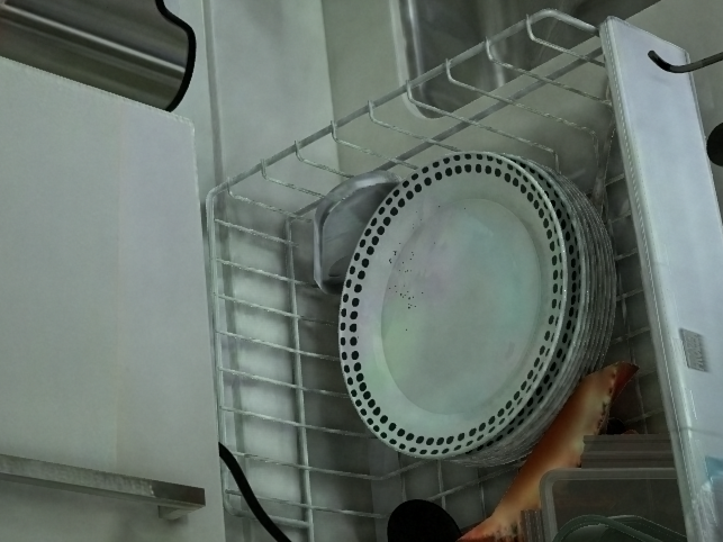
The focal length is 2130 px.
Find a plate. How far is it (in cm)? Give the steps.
Location: (441, 330)
Edge pixels: (414, 456), (490, 153)
Size in the image = √((490 - 414)² + (456 - 153)²) = 312 px
Physical size ≈ 26.3 cm
Depth = focal length · physical size / size in the image = 2130 · 26.3 / 312 = 179.5 cm
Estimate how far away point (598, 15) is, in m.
2.086
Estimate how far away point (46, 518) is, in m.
1.267
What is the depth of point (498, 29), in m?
2.168
